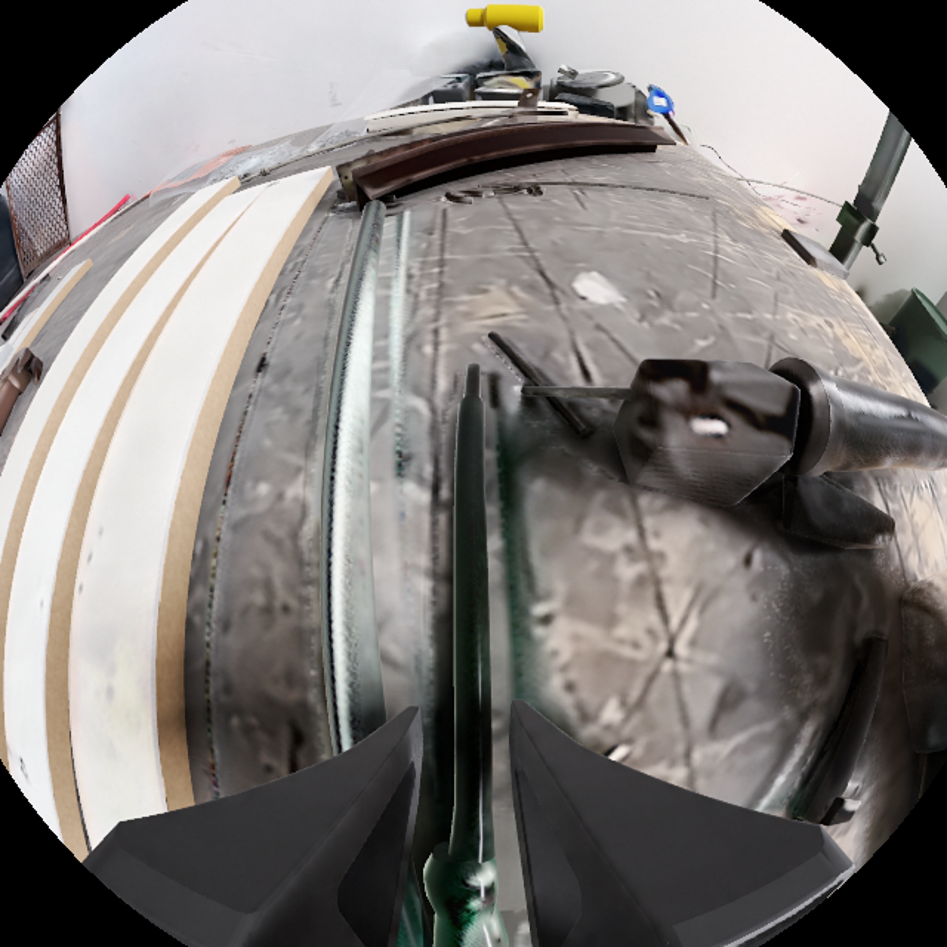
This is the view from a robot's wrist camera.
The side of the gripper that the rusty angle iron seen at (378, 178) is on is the left.
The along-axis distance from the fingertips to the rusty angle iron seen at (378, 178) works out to 13.5 centimeters.
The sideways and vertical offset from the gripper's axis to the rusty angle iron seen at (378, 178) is 6.4 centimeters left and 26.1 centimeters up.
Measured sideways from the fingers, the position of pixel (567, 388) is 3.3 centimeters right.
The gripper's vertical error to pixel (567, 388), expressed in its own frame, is 8.9 centimeters up.
